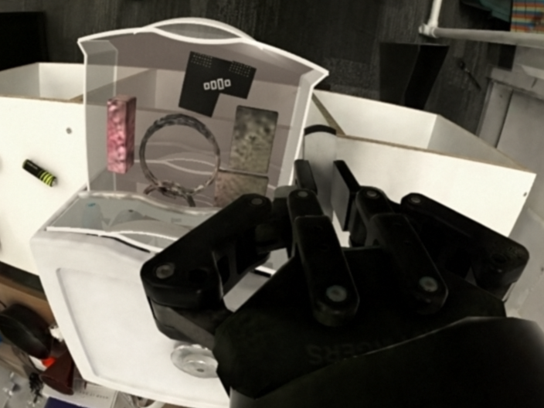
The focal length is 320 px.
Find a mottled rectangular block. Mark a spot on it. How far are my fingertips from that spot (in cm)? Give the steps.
Where the fingertips would meet: pixel (317, 175), depth ≈ 17.0 cm
Mottled rectangular block: pixel (236, 181), depth ≈ 25.6 cm
Ahead = object depth - fingertip depth = 25.6 - 17.0 = 8.6 cm
Right of the fingertips ≈ -5.1 cm
Down from the fingertips ≈ 0.9 cm
Total distance = sqrt(ahead^2 + right^2 + down^2) = sqrt(8.6^2 + (-5.1)^2 + 0.9^2) = 10.0 cm
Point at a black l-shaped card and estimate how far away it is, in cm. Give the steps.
Pixel: (205, 89)
Edges: (183, 80), (248, 94)
Size in pixels = sqrt((248 - 183)^2 + (94 - 80)^2) = 66 px
Actual size ≈ 4.6 cm
Depth = focal length * actual size / size in pixels = 320 * 4.6 / 66 = 22.3 cm
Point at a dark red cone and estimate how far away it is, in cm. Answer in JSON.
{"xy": [62, 365], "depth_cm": 51.5}
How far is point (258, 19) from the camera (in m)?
1.032
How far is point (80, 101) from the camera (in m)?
0.310
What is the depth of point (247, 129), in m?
0.240
